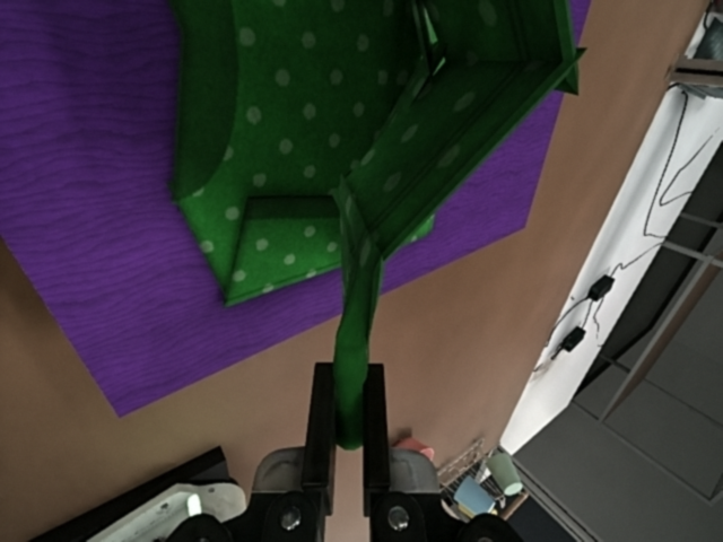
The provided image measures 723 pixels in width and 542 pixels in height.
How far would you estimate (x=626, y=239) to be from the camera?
1.10m

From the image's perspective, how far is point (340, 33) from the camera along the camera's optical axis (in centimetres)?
20.4

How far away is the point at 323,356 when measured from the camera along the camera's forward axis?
483 millimetres

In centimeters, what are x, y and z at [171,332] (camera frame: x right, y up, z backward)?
(-12.3, -4.0, -23.4)

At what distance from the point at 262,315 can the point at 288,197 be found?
0.10 metres

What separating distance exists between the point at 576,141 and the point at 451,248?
41.1 cm

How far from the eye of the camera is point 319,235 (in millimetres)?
257

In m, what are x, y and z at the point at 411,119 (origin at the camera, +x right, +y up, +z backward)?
(0.021, 0.063, -0.150)

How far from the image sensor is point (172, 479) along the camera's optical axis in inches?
15.59

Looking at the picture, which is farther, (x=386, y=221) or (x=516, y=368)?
(x=516, y=368)

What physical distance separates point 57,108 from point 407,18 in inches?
6.90

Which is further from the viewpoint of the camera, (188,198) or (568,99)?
(568,99)

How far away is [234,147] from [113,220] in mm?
72

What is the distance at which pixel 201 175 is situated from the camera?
19.6 centimetres

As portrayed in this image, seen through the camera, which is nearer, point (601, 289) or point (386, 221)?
point (386, 221)

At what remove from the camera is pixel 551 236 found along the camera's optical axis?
2.442 feet

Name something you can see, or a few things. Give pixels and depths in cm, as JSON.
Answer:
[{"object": "blue cup", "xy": [479, 497], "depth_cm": 96.5}, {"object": "green cup", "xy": [504, 469], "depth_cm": 104.8}, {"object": "power brick", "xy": [598, 286], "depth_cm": 109.5}, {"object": "cup rack", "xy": [481, 453], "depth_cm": 117.9}]

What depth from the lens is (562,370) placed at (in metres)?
1.43
